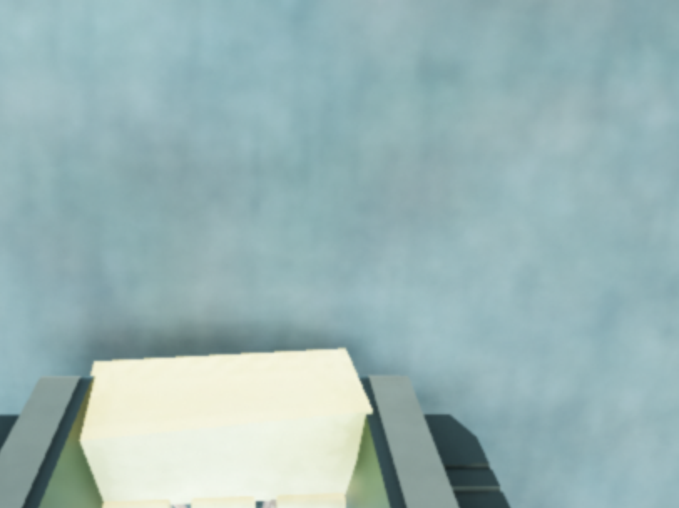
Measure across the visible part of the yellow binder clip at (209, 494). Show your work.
Real span ≈ 3.3 cm
Edge pixels: (103, 500), (347, 488)
Span in the image = √((347 − 103)² + (500 − 488)²) = 244 px
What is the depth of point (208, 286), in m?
0.113
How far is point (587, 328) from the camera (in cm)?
11.6
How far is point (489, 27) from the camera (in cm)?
9.9
